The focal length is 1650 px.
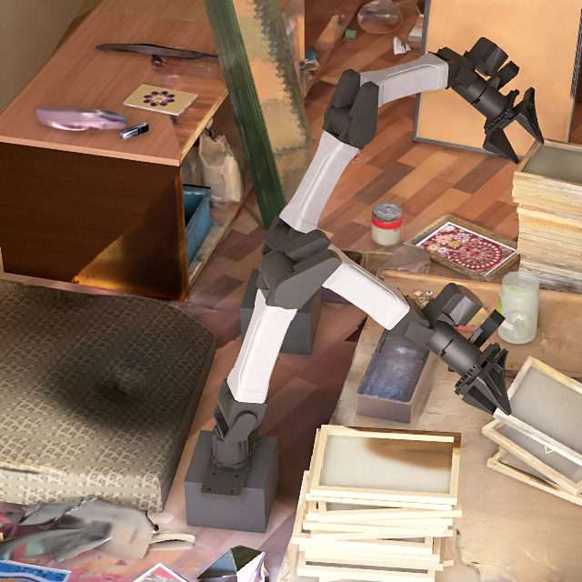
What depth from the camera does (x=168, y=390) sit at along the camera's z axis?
10.227 feet

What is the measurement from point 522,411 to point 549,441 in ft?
0.256

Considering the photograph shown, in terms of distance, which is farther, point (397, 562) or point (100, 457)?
point (100, 457)

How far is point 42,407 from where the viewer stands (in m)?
3.062

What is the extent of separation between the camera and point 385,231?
3594mm

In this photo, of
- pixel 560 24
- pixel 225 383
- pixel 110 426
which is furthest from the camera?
pixel 560 24

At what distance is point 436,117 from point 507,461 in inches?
51.07

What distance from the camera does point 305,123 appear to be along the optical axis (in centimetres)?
372.7

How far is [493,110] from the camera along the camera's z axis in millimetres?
3326

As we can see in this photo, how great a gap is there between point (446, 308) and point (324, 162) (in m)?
0.504

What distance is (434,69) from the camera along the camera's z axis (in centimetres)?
321.8

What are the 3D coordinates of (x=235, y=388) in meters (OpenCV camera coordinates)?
(-0.093, 0.165, 2.778)

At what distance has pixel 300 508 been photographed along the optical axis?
104.53 inches

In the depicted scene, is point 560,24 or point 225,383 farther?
point 560,24

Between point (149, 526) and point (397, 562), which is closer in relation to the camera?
point (397, 562)

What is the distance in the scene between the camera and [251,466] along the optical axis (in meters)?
2.868

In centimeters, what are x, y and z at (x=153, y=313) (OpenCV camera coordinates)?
(-28.0, 4.5, 335.1)

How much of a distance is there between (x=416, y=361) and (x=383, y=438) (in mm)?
387

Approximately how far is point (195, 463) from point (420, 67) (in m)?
0.909

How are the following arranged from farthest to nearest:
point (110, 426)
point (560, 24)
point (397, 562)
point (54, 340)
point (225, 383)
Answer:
point (560, 24), point (54, 340), point (110, 426), point (225, 383), point (397, 562)

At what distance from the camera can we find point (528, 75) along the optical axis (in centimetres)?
382.7

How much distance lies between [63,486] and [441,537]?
2.289ft

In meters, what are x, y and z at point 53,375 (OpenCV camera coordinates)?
(-0.456, 0.161, 3.161)
